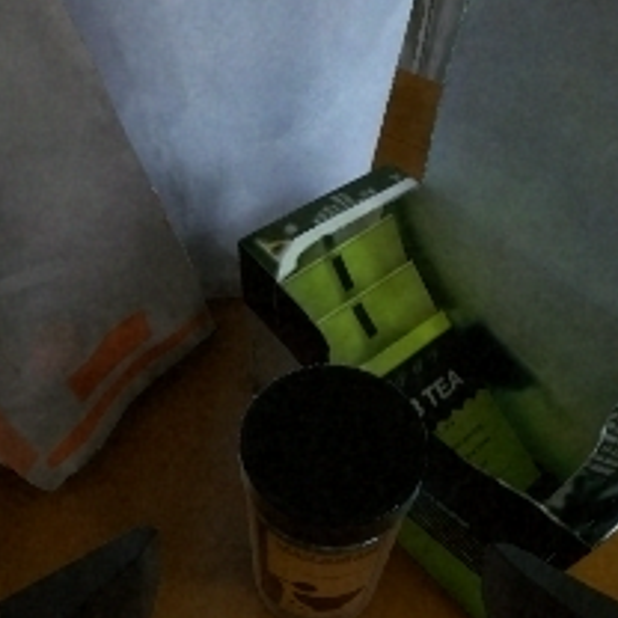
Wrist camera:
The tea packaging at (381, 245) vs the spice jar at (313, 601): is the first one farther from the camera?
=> Yes.
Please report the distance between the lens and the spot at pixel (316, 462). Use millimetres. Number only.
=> 132
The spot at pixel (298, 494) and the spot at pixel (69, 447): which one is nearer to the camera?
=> spot at pixel (298, 494)
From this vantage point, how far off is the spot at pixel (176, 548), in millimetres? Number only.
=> 205
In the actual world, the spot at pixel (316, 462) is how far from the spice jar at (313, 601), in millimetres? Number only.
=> 58
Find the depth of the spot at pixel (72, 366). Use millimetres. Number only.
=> 203
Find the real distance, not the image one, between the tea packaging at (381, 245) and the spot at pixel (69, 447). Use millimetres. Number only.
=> 140
